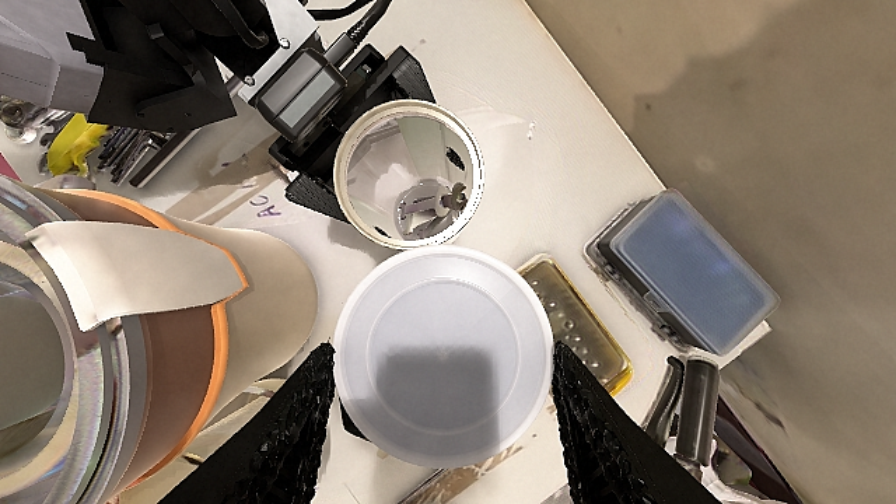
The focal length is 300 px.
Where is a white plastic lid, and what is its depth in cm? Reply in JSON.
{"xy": [408, 357], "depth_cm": 12.0}
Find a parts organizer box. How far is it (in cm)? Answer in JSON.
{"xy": [709, 286], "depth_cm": 30.0}
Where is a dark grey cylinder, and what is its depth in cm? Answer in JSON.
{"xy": [696, 403], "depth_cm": 30.7}
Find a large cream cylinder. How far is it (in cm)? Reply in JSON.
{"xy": [191, 275], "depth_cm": 17.0}
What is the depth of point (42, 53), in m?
0.157
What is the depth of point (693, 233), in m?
0.300
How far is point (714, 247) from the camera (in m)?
0.300
